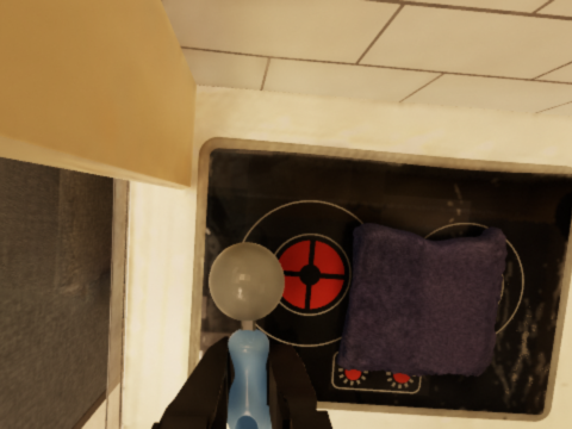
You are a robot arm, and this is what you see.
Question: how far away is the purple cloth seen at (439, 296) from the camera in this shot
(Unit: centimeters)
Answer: Its depth is about 16.3 centimeters.

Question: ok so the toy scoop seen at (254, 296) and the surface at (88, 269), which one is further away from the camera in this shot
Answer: The surface at (88, 269) sits farther back.

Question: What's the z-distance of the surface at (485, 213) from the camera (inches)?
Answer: Somewhere near 7.1 inches.

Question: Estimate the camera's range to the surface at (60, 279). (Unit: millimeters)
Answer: It's roughly 224 millimeters from the lens.

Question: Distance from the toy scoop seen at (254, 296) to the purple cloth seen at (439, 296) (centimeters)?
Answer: It's about 13.6 centimeters.

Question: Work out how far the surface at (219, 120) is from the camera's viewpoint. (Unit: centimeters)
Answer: Approximately 15.0 centimeters.

